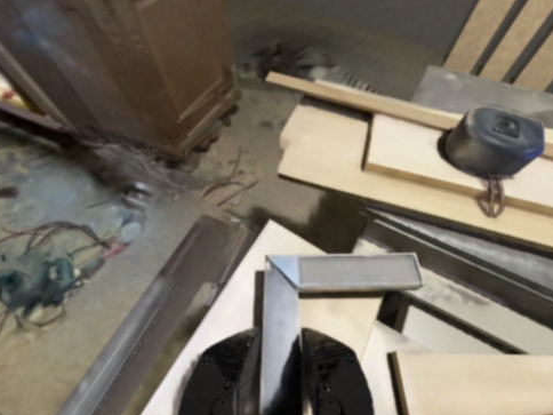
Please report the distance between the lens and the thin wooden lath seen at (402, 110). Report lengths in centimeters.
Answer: 34.5
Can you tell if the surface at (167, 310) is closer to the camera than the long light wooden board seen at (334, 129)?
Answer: Yes
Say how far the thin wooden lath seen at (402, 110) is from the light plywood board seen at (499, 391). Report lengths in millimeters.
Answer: 331
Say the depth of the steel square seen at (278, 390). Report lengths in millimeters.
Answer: 159
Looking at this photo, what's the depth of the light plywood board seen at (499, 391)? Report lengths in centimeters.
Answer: 17.8
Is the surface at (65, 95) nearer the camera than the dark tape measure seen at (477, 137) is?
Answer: No
